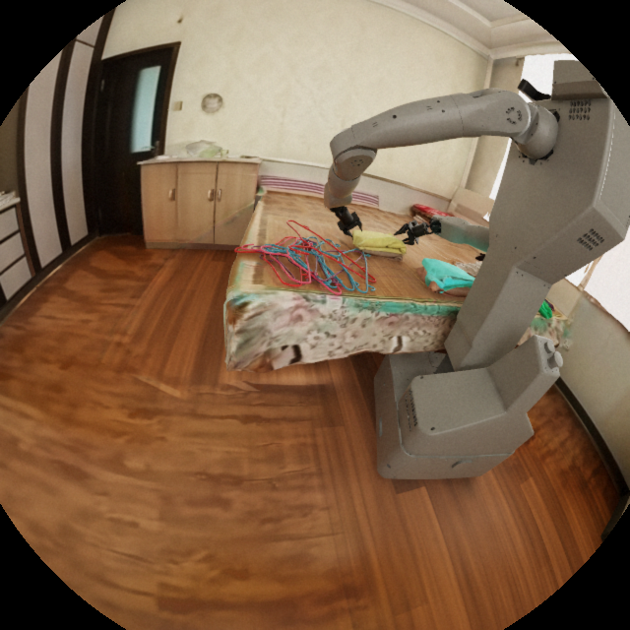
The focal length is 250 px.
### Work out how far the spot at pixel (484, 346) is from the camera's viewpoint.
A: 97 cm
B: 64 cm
B

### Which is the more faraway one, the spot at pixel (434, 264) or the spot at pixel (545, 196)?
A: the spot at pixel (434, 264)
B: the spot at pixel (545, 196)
A

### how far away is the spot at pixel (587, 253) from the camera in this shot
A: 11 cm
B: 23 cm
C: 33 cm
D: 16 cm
C

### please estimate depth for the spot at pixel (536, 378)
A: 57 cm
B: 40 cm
B

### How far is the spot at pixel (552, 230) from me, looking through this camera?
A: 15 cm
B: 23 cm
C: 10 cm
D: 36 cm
D

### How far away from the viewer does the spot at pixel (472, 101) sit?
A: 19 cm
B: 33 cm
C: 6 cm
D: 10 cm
B

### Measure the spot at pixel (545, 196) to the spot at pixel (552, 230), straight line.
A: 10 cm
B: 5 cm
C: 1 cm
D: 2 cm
A

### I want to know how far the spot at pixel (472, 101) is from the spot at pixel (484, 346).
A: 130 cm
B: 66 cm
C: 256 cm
B

